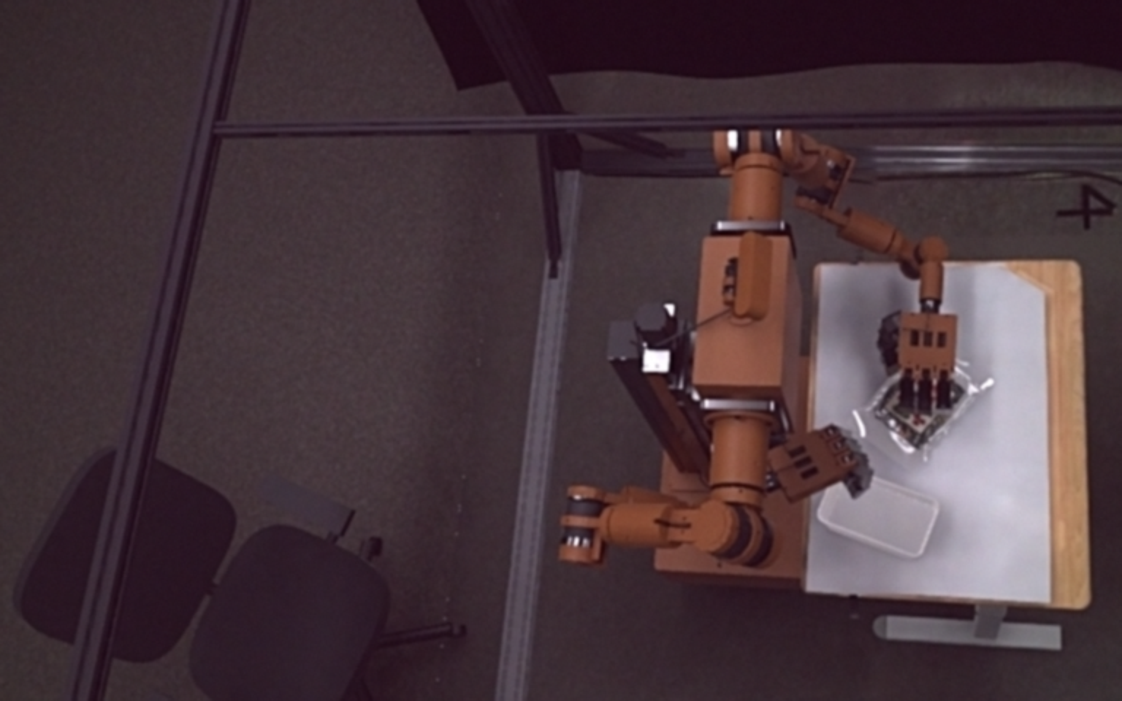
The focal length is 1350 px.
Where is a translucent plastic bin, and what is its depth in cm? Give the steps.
Pixel: (867, 517)
Edge pixels: (825, 492), (930, 532)
Apparent size = √((930 − 825)² + (532 − 492)²) = 112 px
Physical size ≈ 24.1 cm
Depth = focal length × physical size ÷ apparent size = 1350 × 24.1 ÷ 112 = 290.5 cm
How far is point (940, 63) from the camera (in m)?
4.04
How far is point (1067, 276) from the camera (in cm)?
307.7
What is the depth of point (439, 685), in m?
3.76
